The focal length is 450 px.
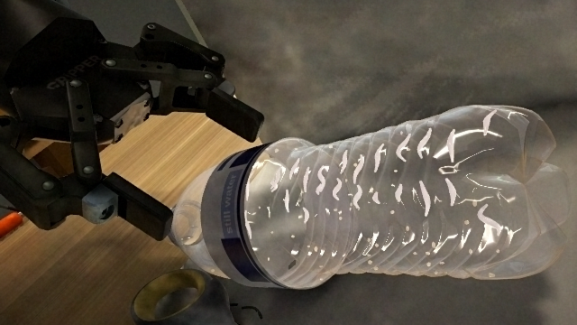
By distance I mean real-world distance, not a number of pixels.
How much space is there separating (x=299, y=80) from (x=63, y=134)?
0.15 meters

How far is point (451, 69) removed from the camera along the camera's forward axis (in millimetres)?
264

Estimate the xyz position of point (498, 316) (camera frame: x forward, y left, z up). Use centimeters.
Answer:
(15.7, -7.3, -5.4)

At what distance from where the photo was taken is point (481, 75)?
0.847 ft

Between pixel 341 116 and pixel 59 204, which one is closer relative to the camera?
pixel 59 204

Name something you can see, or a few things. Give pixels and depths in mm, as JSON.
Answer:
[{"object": "clear plastic water bottle", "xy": [417, 209], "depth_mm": 133}, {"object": "scissors", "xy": [207, 305], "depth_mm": 216}]

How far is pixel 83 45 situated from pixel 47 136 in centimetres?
6.3

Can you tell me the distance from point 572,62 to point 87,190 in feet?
0.82

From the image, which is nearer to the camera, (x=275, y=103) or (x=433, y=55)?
(x=433, y=55)

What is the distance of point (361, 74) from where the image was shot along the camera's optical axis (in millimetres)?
292

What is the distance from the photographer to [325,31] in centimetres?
28.5

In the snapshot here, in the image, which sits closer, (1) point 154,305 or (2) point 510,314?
(2) point 510,314

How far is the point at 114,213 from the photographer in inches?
8.85

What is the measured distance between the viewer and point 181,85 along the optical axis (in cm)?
27.6

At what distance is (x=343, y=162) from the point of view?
158mm

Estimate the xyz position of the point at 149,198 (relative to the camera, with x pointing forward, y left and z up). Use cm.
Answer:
(21.7, 6.7, -1.7)

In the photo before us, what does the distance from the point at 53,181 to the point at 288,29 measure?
6.68 inches

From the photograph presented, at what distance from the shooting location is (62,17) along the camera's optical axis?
24.6cm
